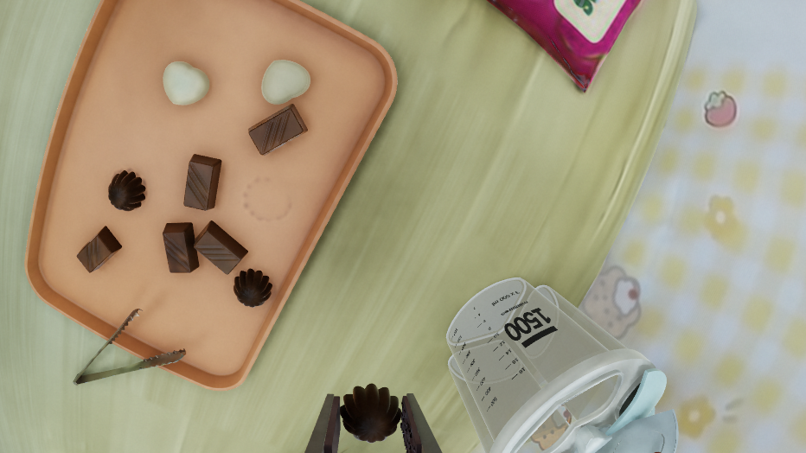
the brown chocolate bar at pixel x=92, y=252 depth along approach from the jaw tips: 0.066 metres
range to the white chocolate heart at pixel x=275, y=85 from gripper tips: 0.201 metres
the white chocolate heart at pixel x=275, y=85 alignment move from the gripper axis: 0.060 metres to the left, 0.187 metres up
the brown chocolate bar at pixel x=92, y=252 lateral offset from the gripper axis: 0.213 metres to the left
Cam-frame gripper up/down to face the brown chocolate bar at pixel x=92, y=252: Up
